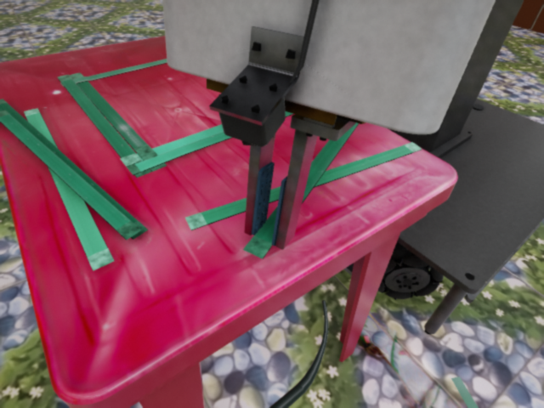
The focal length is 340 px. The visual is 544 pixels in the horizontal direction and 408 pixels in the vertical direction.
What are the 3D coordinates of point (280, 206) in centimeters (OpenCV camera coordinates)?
(0.5, 0.2, 21.8)

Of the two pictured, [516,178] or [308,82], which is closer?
[308,82]

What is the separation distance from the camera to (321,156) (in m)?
0.31

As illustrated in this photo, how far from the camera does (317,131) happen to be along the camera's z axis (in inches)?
6.80

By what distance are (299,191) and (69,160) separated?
25.2 cm

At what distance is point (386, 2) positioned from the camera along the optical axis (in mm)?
131

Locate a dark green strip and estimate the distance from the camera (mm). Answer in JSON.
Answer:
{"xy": [72, 178], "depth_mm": 307}

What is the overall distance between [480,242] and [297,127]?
1.514 feet

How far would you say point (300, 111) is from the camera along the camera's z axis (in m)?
0.17

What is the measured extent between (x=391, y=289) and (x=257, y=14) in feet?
2.24

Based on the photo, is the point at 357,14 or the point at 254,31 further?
the point at 254,31

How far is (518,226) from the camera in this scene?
0.54 meters

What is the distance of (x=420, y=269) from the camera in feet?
2.19

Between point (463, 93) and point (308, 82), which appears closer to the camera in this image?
point (308, 82)

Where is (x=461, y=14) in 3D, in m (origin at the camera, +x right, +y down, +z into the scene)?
(0.070, -0.070, 0.123)

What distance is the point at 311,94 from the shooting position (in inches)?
6.37

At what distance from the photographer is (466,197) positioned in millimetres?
585

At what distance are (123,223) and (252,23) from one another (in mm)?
186
